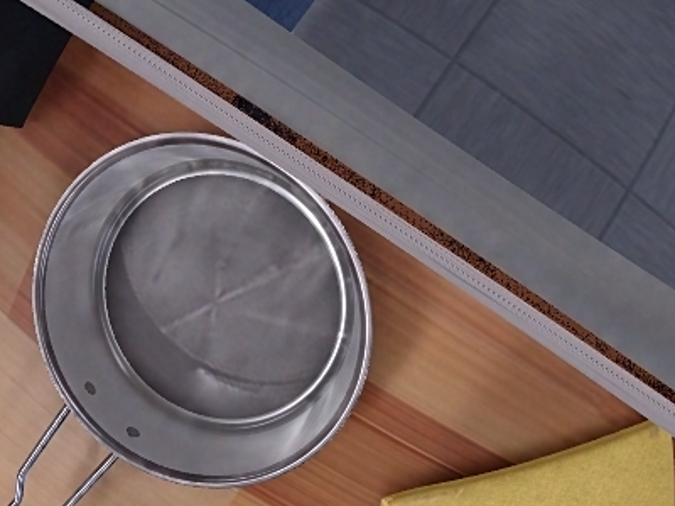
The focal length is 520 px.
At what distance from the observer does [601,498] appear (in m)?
0.153

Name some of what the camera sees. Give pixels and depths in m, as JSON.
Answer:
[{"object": "saucepan", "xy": [184, 252], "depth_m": 0.160}]

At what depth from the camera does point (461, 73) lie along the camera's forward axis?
64.7 cm

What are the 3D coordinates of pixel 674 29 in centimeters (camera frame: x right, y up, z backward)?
(49.5, 33.4, -61.3)

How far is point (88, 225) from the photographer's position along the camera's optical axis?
150mm

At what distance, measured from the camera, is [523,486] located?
0.507 feet

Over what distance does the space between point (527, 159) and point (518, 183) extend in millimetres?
34

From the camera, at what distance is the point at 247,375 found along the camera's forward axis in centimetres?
16.3

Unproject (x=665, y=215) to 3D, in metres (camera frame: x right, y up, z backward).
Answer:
(0.469, 0.052, -0.646)

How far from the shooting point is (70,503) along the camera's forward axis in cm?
14.1

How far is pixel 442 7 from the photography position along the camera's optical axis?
638mm

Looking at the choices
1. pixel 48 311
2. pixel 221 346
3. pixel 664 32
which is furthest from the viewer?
pixel 664 32

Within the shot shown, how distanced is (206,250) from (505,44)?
0.613 m

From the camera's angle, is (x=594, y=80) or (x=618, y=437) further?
(x=594, y=80)

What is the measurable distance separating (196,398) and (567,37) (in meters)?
0.682

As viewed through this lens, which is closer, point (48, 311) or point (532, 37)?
point (48, 311)

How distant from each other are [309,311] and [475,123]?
1.837ft

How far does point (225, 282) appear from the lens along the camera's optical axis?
0.161m
